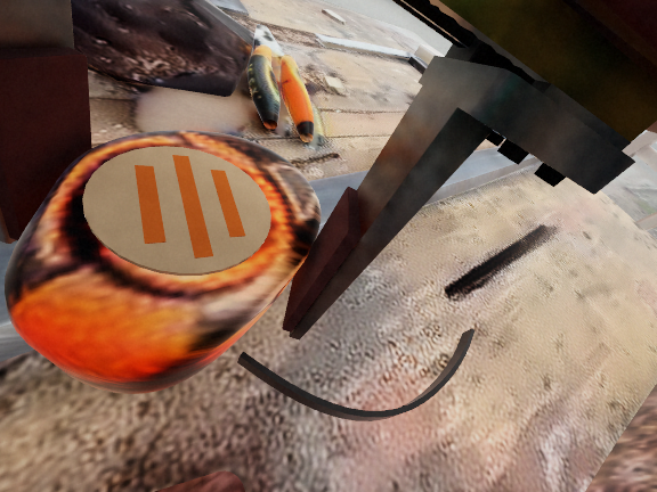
### How far back from the lens is point column 599, row 27 in mm? Format: JSON
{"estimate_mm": 34}

### How far is the pliers located at column 257, row 82 from me, looking through this camera in mm? Format: JSON
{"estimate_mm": 237}

### Point column 230, row 30 or the orange tape measure located at column 210, row 237, farther from camera? Format: JSON
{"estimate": "point column 230, row 30"}

### which one closer to camera, point column 210, row 18 or point column 269, row 234? Format: JSON
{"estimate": "point column 269, row 234"}

### If I'm looking through this camera, how far away is point column 638, row 435 in mm? Format: JSON
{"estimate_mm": 178}

### What's the distance to point column 218, row 252 from the camera position in mm? Format: JSON
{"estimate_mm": 64}

